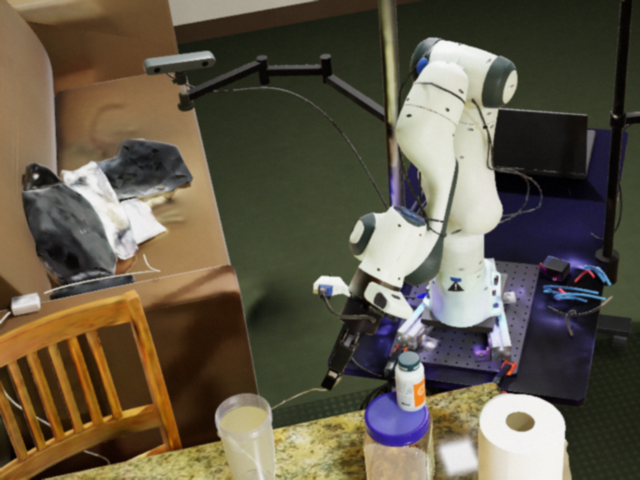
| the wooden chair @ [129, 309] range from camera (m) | 2.53 |
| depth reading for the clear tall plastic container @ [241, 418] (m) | 2.10 |
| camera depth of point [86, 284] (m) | 3.20 |
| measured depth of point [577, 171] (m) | 3.22 |
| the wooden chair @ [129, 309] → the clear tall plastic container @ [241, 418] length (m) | 0.54 |
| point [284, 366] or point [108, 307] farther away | point [284, 366] |
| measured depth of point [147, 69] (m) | 2.71 |
